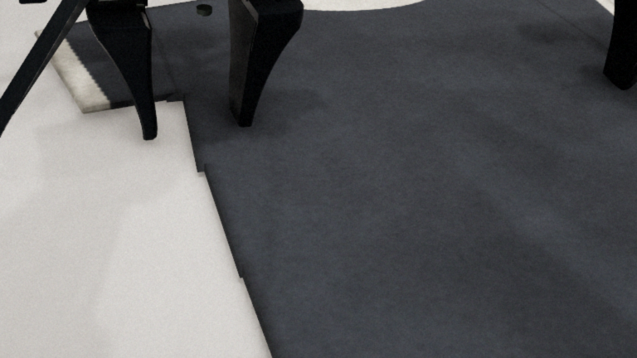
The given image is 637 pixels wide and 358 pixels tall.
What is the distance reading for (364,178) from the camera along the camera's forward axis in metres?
0.31

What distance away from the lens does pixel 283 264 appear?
261 mm

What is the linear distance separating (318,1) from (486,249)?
0.869 feet

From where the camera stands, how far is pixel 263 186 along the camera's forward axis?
0.981 feet

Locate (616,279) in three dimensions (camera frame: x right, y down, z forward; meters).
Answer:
(0.127, 0.043, 0.274)

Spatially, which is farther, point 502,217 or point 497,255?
point 502,217

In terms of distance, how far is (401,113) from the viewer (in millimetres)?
363

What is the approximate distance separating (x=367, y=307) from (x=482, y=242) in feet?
0.22

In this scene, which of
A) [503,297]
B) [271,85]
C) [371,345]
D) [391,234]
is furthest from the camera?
[271,85]

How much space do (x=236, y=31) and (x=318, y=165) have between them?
0.255 ft

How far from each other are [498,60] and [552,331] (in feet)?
0.75

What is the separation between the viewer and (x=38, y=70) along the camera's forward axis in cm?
14.9

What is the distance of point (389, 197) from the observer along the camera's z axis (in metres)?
0.30

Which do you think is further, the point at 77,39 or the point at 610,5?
the point at 610,5

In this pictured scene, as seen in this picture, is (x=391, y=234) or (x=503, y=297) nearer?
(x=503, y=297)

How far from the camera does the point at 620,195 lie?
0.32 m

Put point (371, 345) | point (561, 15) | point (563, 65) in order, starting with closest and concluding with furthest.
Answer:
point (371, 345), point (563, 65), point (561, 15)

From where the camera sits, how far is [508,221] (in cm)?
29.7

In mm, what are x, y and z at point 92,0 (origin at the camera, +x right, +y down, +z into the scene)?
(-94, -74, 268)

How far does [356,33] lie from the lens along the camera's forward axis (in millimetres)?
439

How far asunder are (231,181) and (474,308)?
12.2cm

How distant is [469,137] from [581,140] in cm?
6.5

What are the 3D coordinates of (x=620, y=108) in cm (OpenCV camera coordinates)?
(18.4, -4.3, 39.3)
